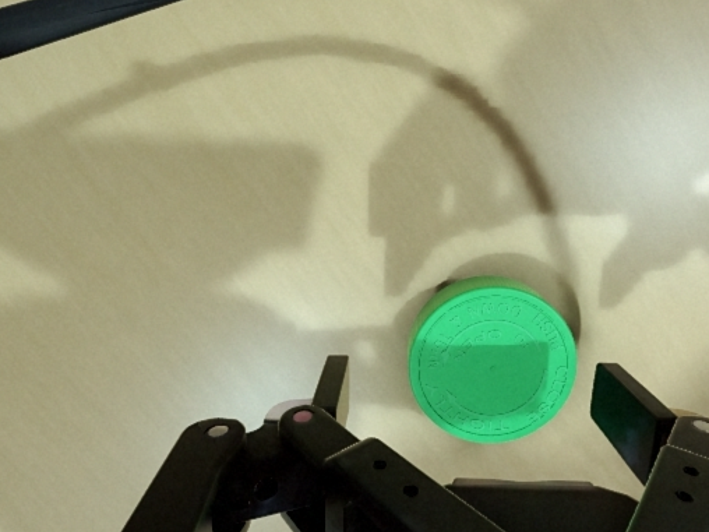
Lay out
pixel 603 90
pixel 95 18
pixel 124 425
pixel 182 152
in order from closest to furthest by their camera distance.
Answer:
pixel 95 18, pixel 603 90, pixel 182 152, pixel 124 425

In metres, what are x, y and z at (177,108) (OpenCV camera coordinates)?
(-0.070, -0.064, 0.187)

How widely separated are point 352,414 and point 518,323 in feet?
0.29

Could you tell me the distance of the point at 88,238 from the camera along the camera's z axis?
20.3cm

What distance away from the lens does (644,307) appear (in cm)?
18.0

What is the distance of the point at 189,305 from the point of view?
0.20m

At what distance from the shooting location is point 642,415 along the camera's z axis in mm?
114

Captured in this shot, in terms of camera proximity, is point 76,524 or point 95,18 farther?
point 76,524

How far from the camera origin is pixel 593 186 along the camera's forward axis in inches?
6.78

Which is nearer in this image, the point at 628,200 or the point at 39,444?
the point at 628,200

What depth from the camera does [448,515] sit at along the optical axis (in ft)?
0.23

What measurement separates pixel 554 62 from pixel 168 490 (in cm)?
18.5

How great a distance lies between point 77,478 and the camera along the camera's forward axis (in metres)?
0.23

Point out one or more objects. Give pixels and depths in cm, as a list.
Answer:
- green lid (517, 360): 17.2 cm

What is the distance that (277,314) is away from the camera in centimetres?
20.1

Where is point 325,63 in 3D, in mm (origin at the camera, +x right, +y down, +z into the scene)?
(-10, -80, 176)
